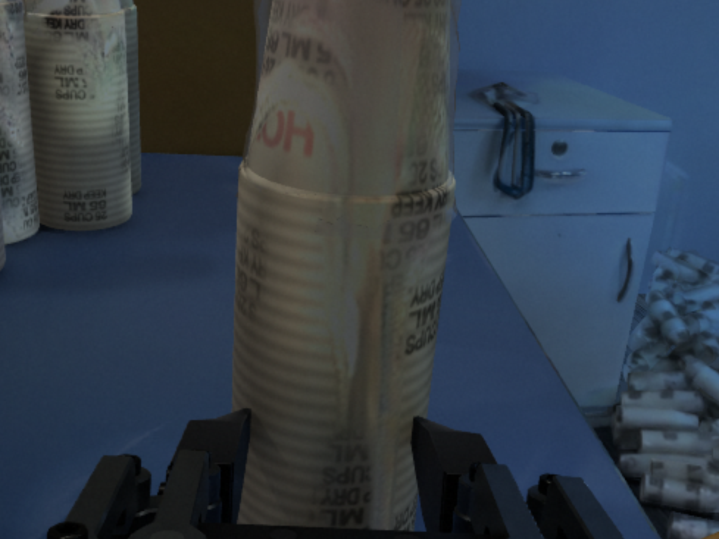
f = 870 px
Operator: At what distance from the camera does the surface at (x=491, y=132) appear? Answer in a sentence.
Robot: That's 168.8 centimetres.
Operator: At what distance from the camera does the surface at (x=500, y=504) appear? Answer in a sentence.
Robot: That's 14.1 centimetres.
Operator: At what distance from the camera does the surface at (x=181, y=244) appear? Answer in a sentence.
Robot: That's 48.6 centimetres.
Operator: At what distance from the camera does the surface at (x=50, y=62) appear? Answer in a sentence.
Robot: That's 45.3 centimetres.
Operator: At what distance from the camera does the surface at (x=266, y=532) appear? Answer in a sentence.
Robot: That's 14.0 centimetres.
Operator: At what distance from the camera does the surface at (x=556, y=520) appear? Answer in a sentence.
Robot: That's 15.1 centimetres.
